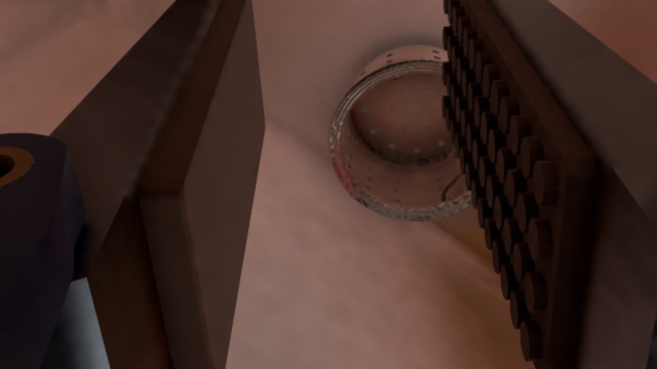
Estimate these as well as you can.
I need the actual distance from the round perforated drain strainer at pixel (424, 178) to the spot at (575, 58), not the on-screen one.
1: 18.1 in 2: 27.3 in 3: 12.0 in
=> 3
distance from camera to the round perforated drain strainer at pixel (424, 178)?
1: 8.4 in 2: 4.9 in 3: 14.5 in
=> 3
How far does the spot at (143, 337) lie from the point of view of this shot?
1: 3.0 in 2: 2.0 in
=> 2
